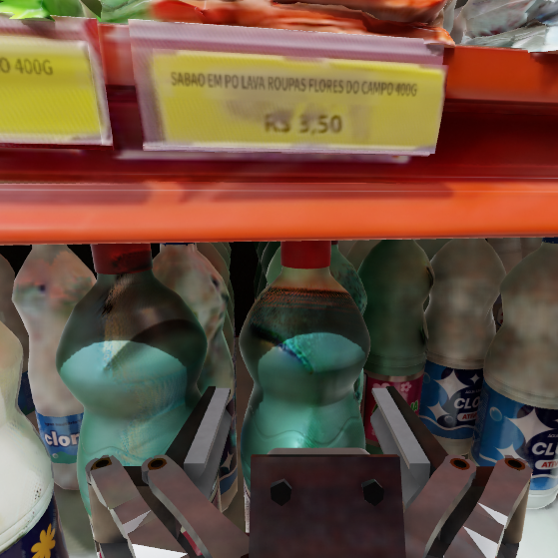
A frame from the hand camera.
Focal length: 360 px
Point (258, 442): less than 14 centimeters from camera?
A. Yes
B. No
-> B
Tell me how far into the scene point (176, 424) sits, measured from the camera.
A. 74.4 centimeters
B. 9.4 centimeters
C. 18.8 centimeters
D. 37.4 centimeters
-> C
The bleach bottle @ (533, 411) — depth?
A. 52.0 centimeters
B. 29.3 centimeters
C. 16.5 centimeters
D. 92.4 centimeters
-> B
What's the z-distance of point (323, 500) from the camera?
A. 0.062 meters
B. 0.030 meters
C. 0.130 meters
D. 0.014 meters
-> A
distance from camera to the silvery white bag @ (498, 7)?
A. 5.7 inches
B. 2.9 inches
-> A
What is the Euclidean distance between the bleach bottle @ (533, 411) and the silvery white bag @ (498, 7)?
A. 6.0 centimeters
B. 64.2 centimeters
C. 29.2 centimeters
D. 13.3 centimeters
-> C
